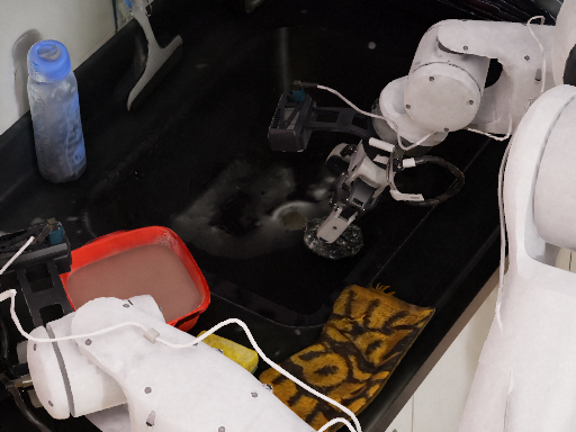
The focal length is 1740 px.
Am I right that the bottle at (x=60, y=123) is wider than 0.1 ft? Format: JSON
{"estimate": true}
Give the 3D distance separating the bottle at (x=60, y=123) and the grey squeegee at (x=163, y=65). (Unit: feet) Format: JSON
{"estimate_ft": 0.7}
